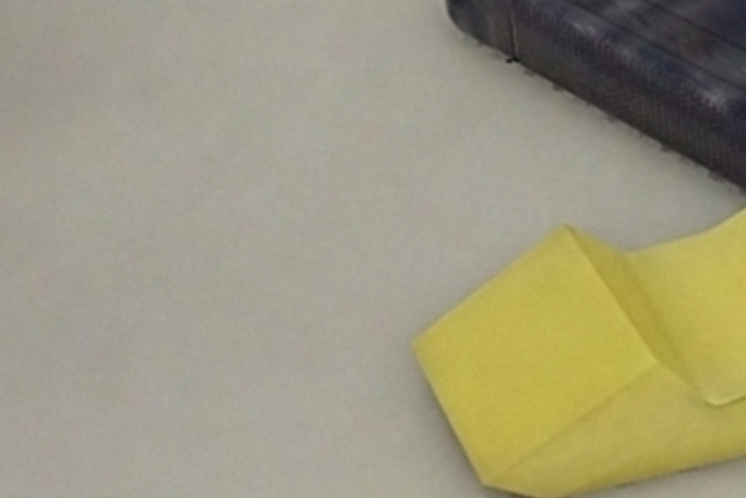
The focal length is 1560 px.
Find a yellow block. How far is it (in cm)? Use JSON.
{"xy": [703, 321], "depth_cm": 41.9}
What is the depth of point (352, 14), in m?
0.577
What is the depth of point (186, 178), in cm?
52.2
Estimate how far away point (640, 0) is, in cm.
51.3
